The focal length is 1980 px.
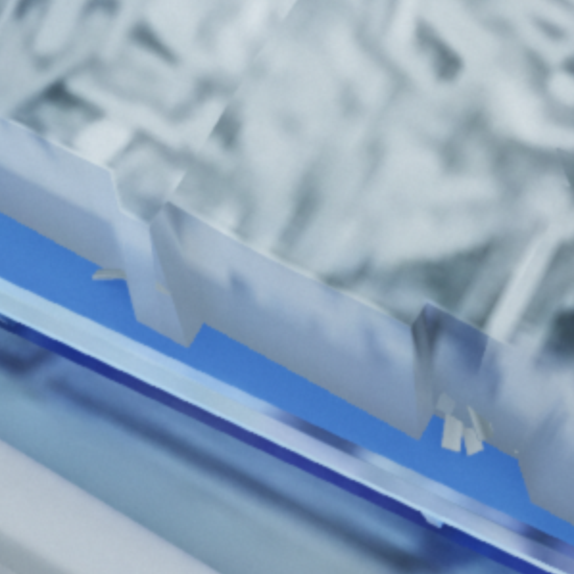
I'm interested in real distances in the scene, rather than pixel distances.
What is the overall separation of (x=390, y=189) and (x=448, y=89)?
1.8 centimetres

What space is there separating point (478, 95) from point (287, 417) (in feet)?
0.253

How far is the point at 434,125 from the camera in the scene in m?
0.292

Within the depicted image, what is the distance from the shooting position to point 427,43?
296mm

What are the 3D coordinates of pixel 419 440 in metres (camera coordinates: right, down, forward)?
(0.021, 0.024, 0.318)

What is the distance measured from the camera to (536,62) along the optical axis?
294mm

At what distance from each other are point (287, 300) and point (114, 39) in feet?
0.155

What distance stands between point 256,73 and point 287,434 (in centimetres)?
7.5

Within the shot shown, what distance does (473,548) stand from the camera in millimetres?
306

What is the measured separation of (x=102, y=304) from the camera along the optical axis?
32.7 centimetres

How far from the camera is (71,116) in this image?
11.57 inches

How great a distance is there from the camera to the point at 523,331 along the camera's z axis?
0.280 m

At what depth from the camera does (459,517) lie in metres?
0.233

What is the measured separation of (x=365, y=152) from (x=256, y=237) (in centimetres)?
2.1

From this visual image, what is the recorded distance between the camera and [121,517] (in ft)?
0.978

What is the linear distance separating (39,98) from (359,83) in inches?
1.90

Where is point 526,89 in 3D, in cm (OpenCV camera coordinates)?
(3.6, -2.9, 29.3)

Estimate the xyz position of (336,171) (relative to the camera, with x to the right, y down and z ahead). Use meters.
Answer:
(0.007, -0.017, 0.289)
